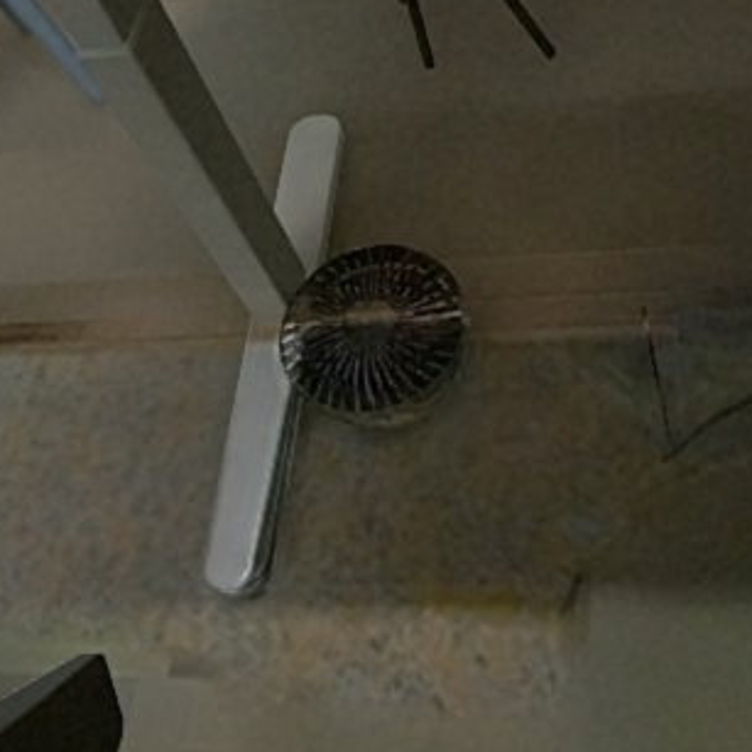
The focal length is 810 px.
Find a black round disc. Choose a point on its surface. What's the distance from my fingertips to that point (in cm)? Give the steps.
Where the fingertips would meet: pixel (485, 688), depth ≈ 11.0 cm
Black round disc: pixel (334, 341), depth ≈ 85.3 cm
Forward = object depth - fingertip depth = 85.3 - 11.0 = 74.3 cm
Right of the fingertips ≈ -16.5 cm
Down from the fingertips ≈ -15.8 cm
Total distance = sqrt(forward^2 + right^2 + down^2) = sqrt(74.3^2 + (-16.5)^2 + (-15.8)^2) = 77.7 cm
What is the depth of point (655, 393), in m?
0.865
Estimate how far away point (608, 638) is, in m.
0.756
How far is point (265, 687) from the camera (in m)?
0.785
